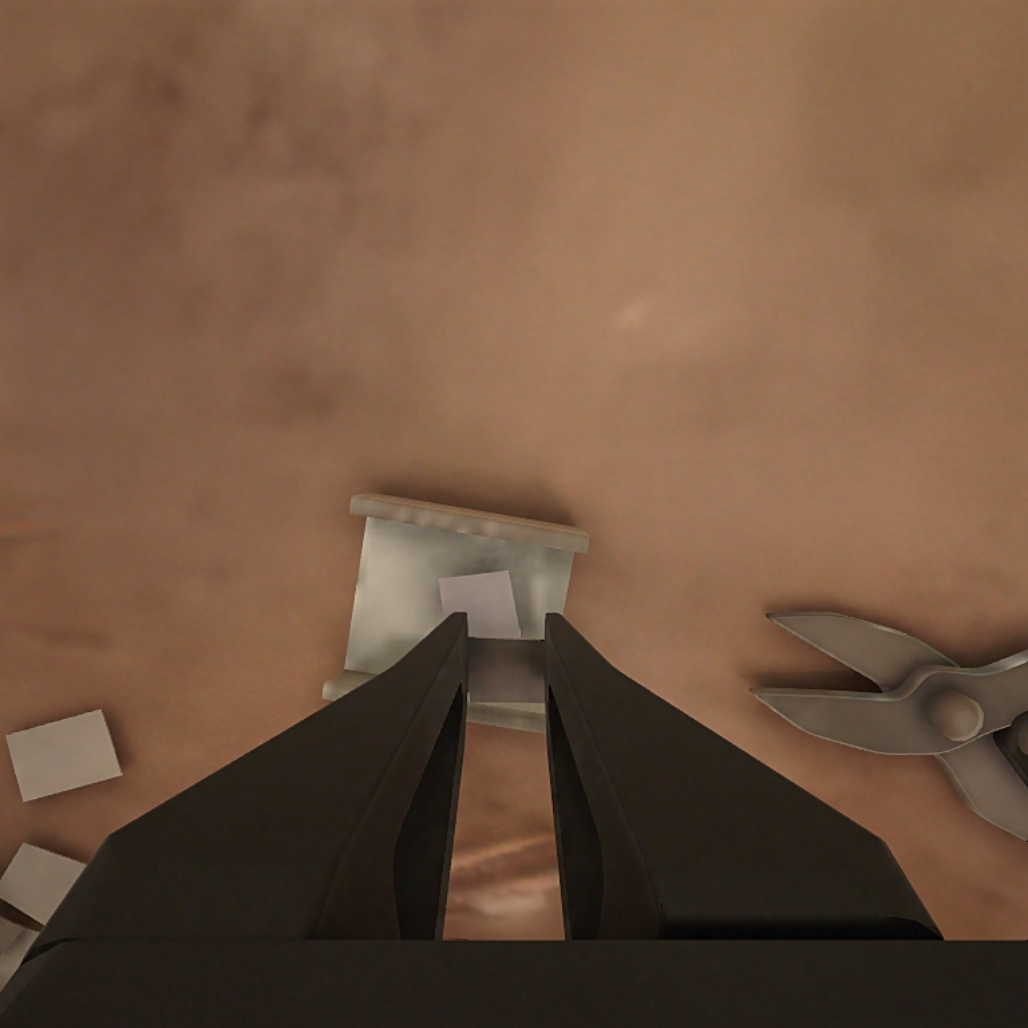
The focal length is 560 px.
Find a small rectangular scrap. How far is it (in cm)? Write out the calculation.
Position in the image: (66, 742)
Edge pixels: (14, 768), (112, 741)
Apparent span = sqrt((112 - 14)^2 + (768 - 741)^2) = 102 px
True span: about 2.7 cm
Distance = focal length * true span / apparent span = 560 * 2.7 / 102 = 14.8 cm
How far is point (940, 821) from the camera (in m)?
0.16
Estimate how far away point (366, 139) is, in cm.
14.4
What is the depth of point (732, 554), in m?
0.16
